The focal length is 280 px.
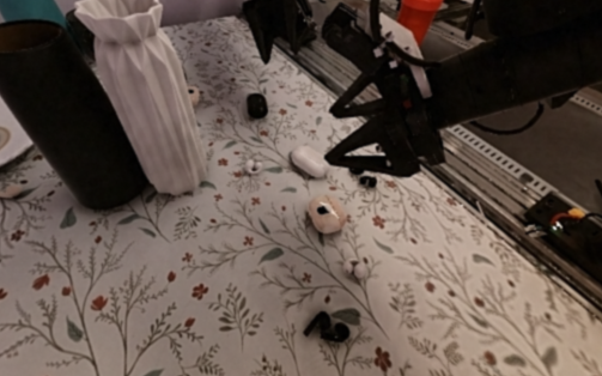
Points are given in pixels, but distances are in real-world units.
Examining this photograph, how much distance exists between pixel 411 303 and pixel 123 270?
33.9 cm

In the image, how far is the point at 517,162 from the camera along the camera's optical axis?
512 mm

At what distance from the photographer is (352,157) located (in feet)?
0.893

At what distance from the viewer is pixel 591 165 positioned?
20.69 inches

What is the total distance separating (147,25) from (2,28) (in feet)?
0.477

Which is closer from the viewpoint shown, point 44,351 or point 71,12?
point 44,351

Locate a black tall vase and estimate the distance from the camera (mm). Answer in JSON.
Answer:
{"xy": [71, 101], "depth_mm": 256}

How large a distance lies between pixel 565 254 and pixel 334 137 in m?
0.367

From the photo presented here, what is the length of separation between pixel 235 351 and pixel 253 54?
62.2 centimetres

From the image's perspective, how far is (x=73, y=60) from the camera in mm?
246

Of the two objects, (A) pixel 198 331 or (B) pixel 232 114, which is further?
(B) pixel 232 114

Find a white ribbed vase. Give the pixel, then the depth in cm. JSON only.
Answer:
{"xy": [144, 65], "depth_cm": 24.3}

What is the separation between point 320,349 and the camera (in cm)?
30.6

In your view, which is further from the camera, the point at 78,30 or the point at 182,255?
the point at 78,30

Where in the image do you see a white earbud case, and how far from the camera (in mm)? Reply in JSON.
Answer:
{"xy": [317, 167], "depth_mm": 424}

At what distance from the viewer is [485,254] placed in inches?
15.43

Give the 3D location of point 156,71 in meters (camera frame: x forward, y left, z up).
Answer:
(0.256, 0.144, 0.117)

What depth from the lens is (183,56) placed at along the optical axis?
62.2 cm

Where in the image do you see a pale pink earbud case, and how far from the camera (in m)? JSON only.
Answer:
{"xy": [321, 210], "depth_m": 0.378}

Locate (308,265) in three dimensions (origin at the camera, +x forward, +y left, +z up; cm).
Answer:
(35.6, -0.7, -9.2)

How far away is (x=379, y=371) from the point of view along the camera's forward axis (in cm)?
30.0

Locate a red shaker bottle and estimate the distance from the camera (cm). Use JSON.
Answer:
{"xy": [417, 11], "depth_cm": 63.1}
